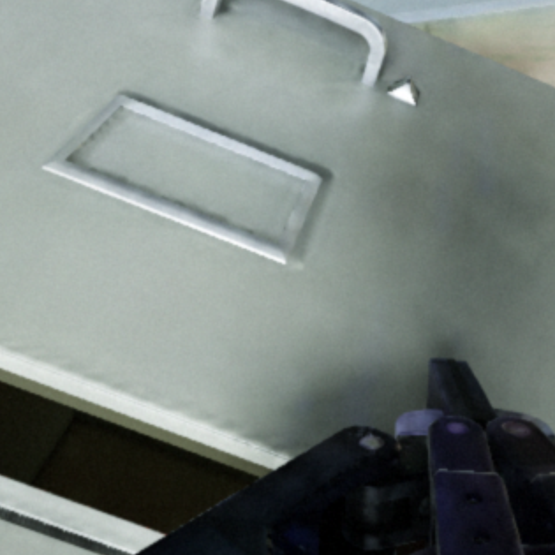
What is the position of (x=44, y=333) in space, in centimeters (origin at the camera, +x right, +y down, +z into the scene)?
(-5.9, 1.4, 16.0)

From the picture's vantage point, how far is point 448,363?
6.21 inches

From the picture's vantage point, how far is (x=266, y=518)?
0.312 ft

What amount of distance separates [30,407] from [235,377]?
1.837 feet

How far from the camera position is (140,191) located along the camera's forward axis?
200 mm

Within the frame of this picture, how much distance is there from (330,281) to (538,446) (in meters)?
0.097

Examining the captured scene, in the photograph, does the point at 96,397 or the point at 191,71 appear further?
the point at 191,71

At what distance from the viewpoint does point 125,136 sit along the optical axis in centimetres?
22.0

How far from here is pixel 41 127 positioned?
8.34 inches

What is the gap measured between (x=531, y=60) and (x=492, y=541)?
1.575 feet

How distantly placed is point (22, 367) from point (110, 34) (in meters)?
0.167

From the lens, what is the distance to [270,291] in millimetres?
187

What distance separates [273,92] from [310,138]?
33 millimetres

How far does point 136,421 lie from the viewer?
0.162 metres

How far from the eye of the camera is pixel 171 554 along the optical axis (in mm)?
89

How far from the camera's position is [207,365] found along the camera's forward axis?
16.5cm

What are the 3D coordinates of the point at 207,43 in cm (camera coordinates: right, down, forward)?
(-3.2, -11.0, 27.8)

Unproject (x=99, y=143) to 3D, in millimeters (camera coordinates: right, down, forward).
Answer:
(-62, -47, 214)
